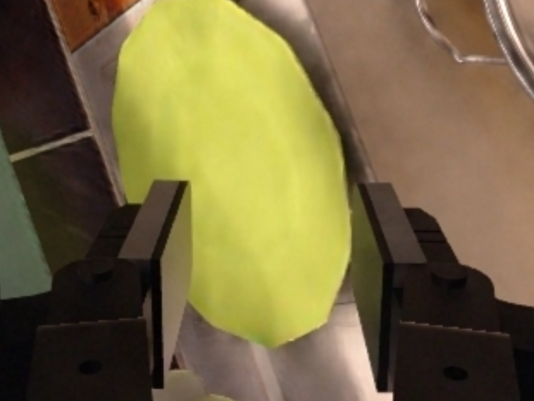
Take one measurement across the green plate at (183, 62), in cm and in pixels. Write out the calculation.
Physical size ≈ 9.7 cm
Edges: (148, 11), (320, 326)
Size in the image = √((320 − 148)² + (326 − 11)²) = 359 px
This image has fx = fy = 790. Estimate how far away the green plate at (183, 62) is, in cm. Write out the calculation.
Distance = focal length × physical size ÷ size in the image = 790 × 9.7 ÷ 359 = 21.3 cm
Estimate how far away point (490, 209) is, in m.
0.215
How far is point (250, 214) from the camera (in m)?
0.221
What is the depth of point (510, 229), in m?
0.218
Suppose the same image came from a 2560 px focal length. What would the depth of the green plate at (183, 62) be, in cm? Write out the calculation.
Distance = focal length × physical size ÷ size in the image = 2560 × 9.7 ÷ 359 = 69.2 cm
